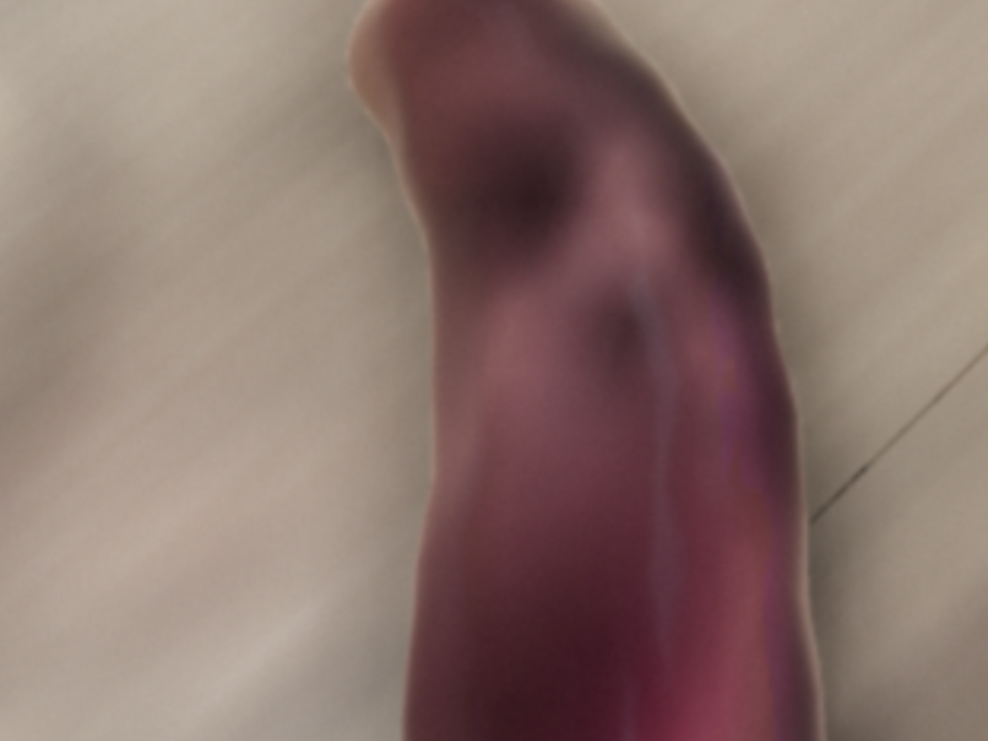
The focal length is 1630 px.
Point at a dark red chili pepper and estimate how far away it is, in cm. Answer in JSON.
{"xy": [568, 444], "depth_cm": 13.6}
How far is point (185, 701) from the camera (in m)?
0.163
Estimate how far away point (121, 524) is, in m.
0.169
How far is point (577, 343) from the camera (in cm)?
13.9
